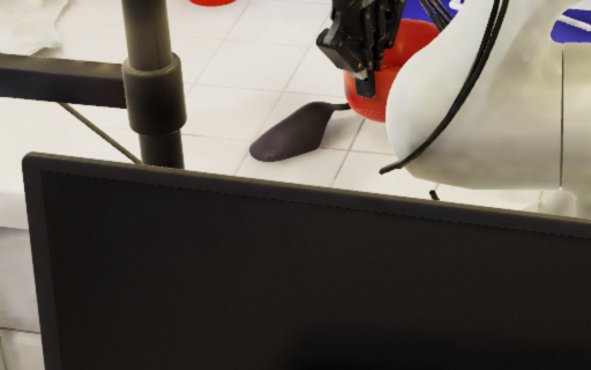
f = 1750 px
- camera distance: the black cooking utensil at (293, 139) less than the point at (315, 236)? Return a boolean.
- False
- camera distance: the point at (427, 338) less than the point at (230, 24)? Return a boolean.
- True
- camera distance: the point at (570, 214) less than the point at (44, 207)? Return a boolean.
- False
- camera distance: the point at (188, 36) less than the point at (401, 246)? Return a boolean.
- False
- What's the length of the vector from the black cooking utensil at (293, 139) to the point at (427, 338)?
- ~36 in
